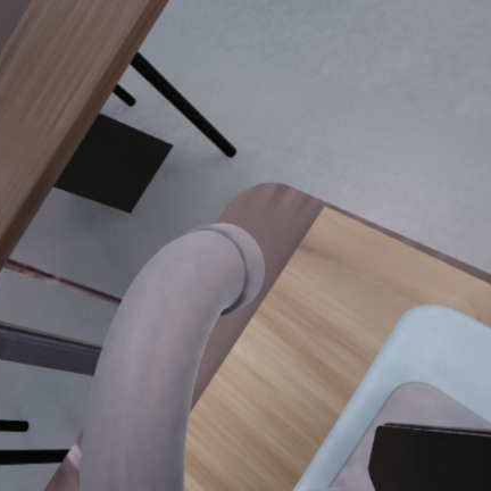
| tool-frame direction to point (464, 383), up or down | down |
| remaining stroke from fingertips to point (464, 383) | 9.0cm |
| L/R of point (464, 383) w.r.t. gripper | right |
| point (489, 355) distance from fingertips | 16.1cm |
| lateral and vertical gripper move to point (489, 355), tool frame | 12.1cm right, 5.0cm down |
